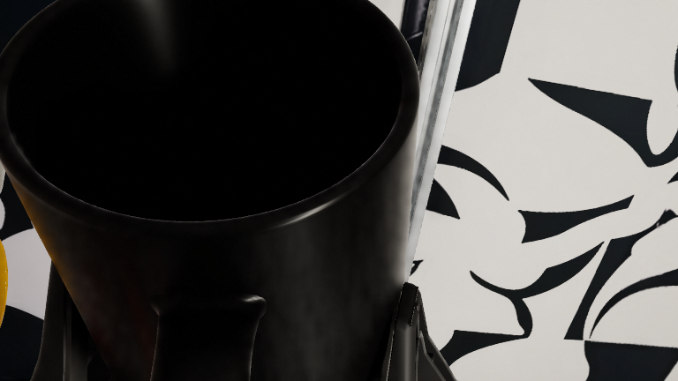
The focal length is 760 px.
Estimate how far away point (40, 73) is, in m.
0.153
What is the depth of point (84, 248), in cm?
13.0
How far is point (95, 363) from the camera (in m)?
0.234
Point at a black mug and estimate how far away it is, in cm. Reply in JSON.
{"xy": [294, 144], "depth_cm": 20.8}
